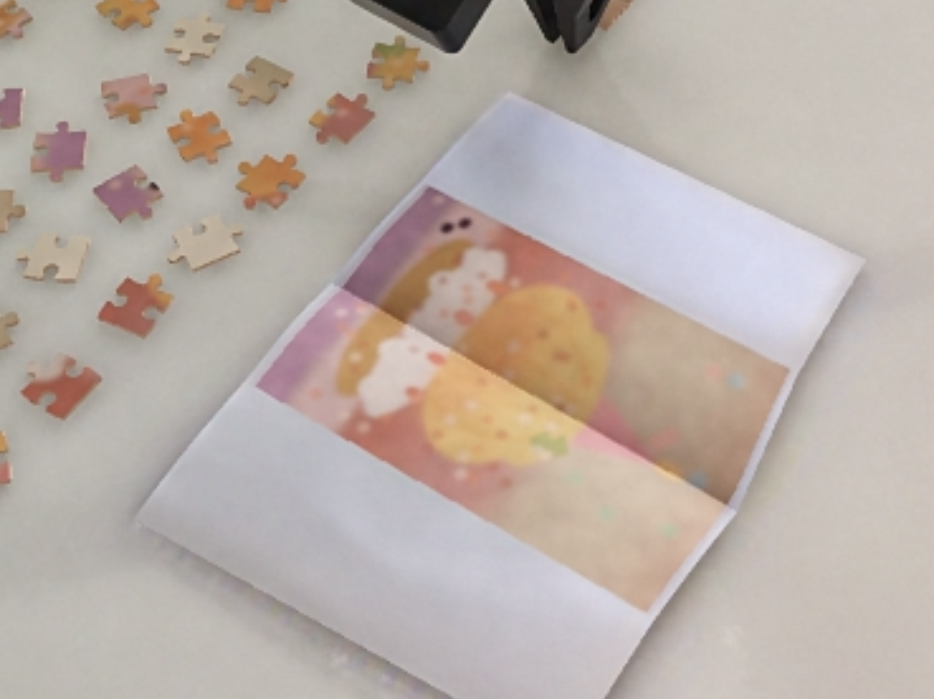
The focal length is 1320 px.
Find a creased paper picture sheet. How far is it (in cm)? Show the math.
Location: (525, 350)
Edge pixels: (323, 291), (731, 518)
Apparent size = sqrt((731 - 323)^2 + (518 - 291)^2) = 467 px
Physical size ≈ 15.1 cm
Distance = focal length * physical size / apparent size = 1320 * 15.1 / 467 = 42.7 cm
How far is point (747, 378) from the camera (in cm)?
41.9
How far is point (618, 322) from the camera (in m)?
0.430
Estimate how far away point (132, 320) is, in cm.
42.7
